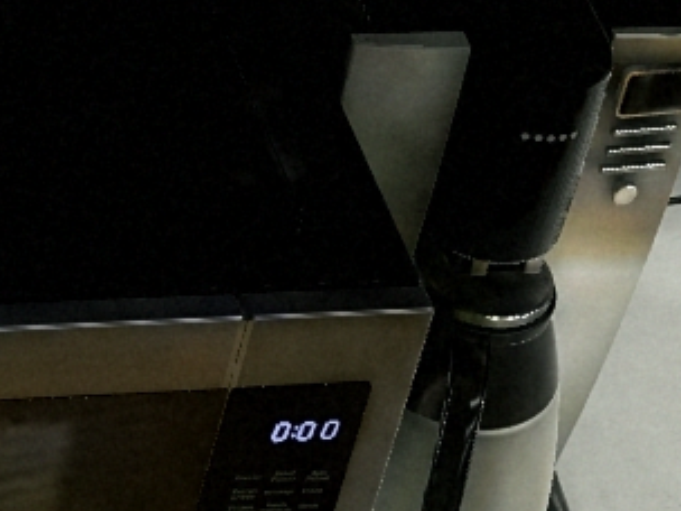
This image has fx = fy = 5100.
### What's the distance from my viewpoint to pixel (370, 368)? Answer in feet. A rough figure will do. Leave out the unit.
8

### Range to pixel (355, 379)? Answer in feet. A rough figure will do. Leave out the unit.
8

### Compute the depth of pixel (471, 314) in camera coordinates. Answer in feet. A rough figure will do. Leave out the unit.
9

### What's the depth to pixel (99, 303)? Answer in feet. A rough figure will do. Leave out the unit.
8

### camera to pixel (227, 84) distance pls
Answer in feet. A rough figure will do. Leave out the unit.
9

